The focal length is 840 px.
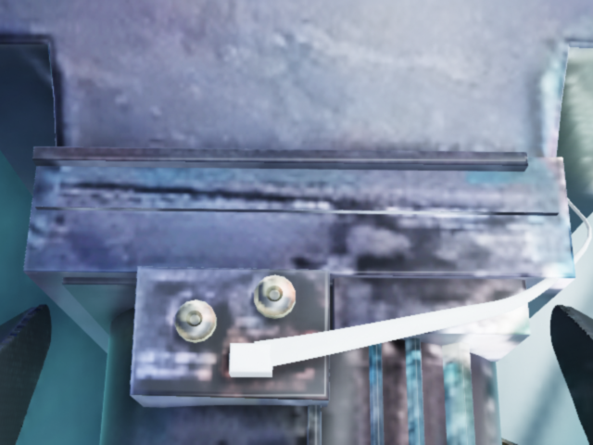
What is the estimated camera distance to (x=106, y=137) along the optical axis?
0.135 m

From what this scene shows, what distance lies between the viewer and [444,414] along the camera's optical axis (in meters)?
0.119

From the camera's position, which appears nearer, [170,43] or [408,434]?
[408,434]

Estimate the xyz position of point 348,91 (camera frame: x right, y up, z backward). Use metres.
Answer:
(0.008, 0.021, -0.136)

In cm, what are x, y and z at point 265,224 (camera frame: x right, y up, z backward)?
(-0.4, 0.0, -11.7)

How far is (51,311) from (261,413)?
120 millimetres

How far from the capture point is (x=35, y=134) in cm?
16.6

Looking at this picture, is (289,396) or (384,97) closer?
(289,396)

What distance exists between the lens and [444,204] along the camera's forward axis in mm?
119

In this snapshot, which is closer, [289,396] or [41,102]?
[289,396]

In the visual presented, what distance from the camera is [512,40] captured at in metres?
0.135

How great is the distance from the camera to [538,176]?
120 mm

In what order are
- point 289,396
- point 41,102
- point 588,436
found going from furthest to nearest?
point 41,102 → point 588,436 → point 289,396

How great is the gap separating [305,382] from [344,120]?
47 millimetres

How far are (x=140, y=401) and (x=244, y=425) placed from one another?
0.047ft

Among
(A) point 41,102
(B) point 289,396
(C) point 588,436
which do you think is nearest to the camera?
(B) point 289,396

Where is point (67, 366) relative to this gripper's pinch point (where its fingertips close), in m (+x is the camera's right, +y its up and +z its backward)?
(-0.059, -0.022, -0.061)

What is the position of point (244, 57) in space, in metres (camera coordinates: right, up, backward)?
(-0.008, 0.026, -0.135)

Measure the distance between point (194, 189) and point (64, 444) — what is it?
0.371 feet

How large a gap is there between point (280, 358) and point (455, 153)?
38mm

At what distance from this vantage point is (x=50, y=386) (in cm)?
21.1

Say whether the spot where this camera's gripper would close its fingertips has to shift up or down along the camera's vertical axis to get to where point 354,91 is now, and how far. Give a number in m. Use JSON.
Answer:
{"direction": "up", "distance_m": 0.036}

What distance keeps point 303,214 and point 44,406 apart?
0.396 feet

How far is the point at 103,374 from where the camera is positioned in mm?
212

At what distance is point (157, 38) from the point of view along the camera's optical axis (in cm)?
13.5

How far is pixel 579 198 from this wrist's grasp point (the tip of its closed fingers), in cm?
8.0

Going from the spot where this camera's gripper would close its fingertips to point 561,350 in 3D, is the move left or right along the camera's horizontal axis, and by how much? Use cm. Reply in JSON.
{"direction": "right", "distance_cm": 4.3}
